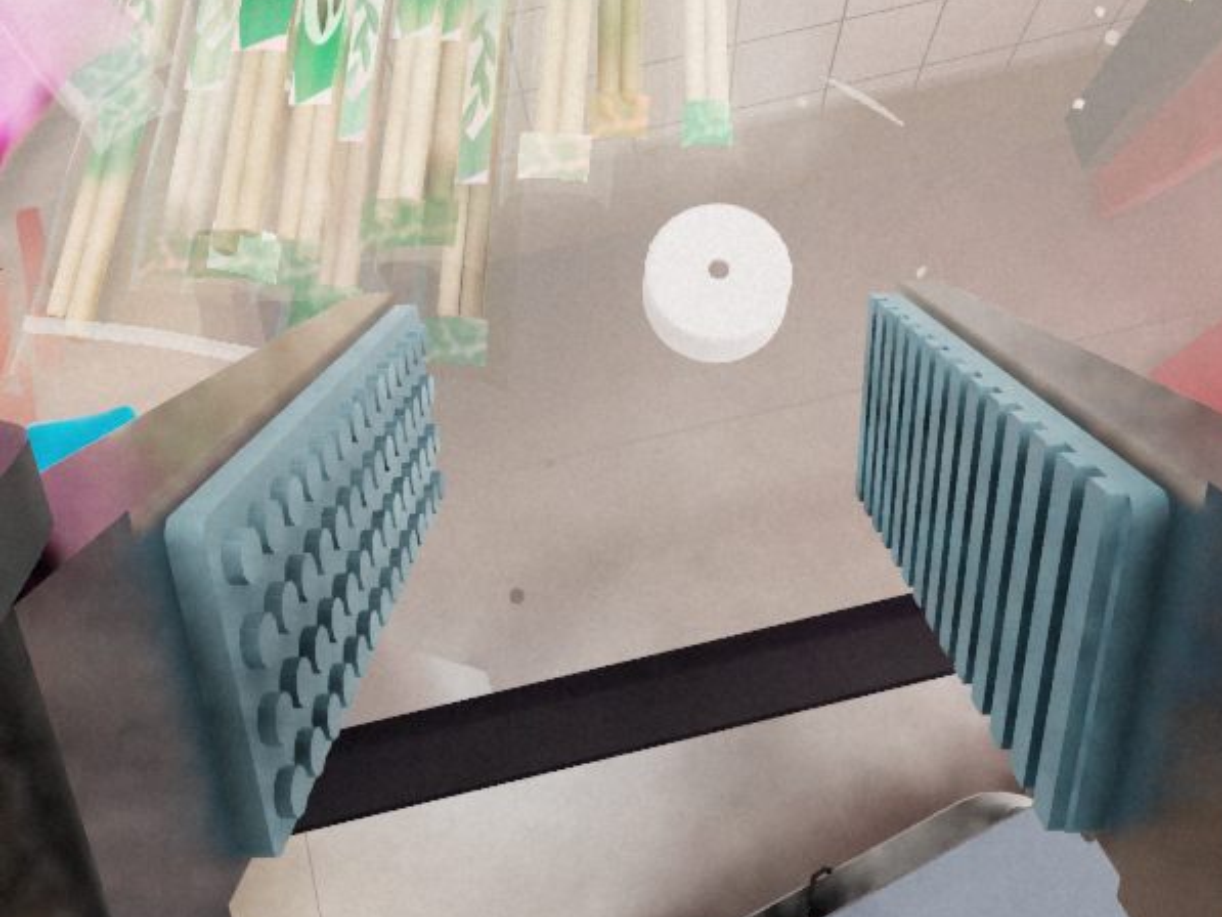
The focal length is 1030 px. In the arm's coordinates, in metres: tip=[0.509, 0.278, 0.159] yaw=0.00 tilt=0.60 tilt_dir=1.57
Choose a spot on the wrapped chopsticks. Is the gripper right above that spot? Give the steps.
Wrapped chopsticks: at (570, 109)
Where the gripper would land: (646, 564)
Gap right in the image ≈ -0.013 m
Gap up in the image ≈ 0.093 m
Image right, in the arm's axes = (cos(yaw), sin(yaw)) = (cos(0.00), sin(0.00)) = (1.000, 0.000)
Image up, in the arm's axes = (-sin(yaw), cos(yaw)) = (0.000, 1.000)
Move = gap right × image right + gap up × image up = -0.013 × (1.000, 0.000) + 0.093 × (0.000, 1.000) = (-0.013, 0.093) m
New position = tip + move = (0.509, 0.278) + (-0.013, 0.093) = (0.496, 0.371) m
Length of the move = √((-0.013)² + 0.093²) = 0.094 m
Lined up (within 0.02 m)? 0.094 ≥ 0.02, so no
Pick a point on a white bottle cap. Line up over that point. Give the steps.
White bottle cap: at (674, 285)
Where the gripper would land: (646, 564)
Gap right in the image ≈ 0.007 m
Gap up in the image ≈ 0.054 m
Image right, in the arm's axes = (cos(yaw), sin(yaw)) = (cos(0.00), sin(0.00)) = (1.000, 0.000)
Image up, in the arm's axes = (-sin(yaw), cos(yaw)) = (0.000, 1.000)
Move = gap right × image right + gap up × image up = 0.007 × (1.000, 0.000) + 0.054 × (0.000, 1.000) = (0.007, 0.054) m
New position = tip + move = (0.509, 0.278) + (0.007, 0.054) = (0.516, 0.332) m
Length of the move = √(0.007² + 0.054²) = 0.054 m
Already lined up (within 0.02 m)? 0.054 ≥ 0.02, so no
